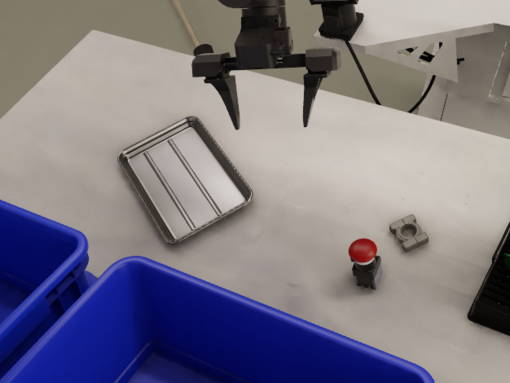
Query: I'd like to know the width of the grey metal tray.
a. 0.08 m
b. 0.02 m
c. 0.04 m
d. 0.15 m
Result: d. 0.15 m
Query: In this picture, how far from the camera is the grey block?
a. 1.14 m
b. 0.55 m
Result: a. 1.14 m
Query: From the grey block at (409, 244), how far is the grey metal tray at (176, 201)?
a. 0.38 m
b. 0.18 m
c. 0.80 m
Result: a. 0.38 m
